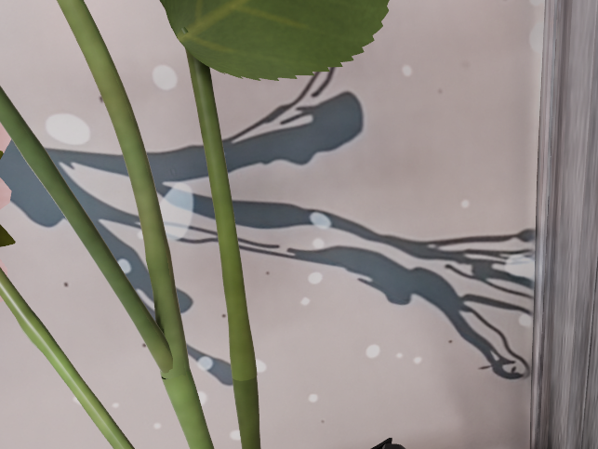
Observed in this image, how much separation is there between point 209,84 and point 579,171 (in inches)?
9.88

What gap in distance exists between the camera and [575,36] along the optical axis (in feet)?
0.98

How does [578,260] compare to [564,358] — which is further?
[564,358]

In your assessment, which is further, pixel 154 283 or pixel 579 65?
pixel 579 65

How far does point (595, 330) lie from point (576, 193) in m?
0.09

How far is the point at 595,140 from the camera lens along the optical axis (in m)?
0.33

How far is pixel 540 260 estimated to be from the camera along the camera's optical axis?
0.38 metres

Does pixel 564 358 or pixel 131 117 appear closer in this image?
pixel 131 117

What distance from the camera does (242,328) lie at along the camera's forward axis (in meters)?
0.14

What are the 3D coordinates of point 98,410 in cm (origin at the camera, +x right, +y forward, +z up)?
(-4.1, 14.1, -3.8)

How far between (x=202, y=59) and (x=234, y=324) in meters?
0.05

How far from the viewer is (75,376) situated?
0.14m

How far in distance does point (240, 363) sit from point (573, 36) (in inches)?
9.30

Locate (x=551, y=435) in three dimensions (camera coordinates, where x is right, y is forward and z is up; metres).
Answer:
(0.148, 0.404, -0.124)

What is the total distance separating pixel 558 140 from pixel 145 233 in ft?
0.89

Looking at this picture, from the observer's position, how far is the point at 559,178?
0.33 m

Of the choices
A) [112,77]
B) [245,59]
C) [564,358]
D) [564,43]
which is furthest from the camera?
[564,358]

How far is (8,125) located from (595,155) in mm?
310

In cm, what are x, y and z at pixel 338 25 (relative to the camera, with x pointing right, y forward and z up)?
(0.7, 12.9, 3.8)

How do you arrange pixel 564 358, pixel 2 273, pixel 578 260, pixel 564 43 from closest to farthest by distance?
pixel 2 273 < pixel 564 43 < pixel 578 260 < pixel 564 358

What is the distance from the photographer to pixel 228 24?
11.9 cm

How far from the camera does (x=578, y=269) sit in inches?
13.91

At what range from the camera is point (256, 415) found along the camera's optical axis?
0.14m
